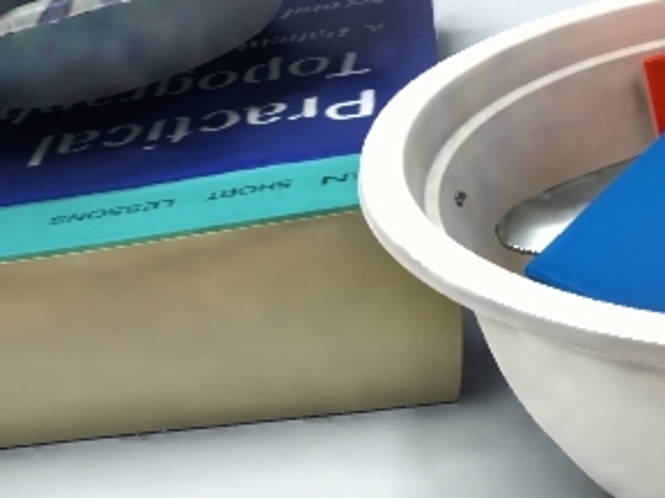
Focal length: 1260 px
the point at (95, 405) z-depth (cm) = 26.4
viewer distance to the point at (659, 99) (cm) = 24.0
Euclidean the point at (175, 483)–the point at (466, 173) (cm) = 8.3
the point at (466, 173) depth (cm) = 24.1
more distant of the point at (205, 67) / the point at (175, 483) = point at (205, 67)
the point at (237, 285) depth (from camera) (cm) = 24.8
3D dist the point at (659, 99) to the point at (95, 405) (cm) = 12.9
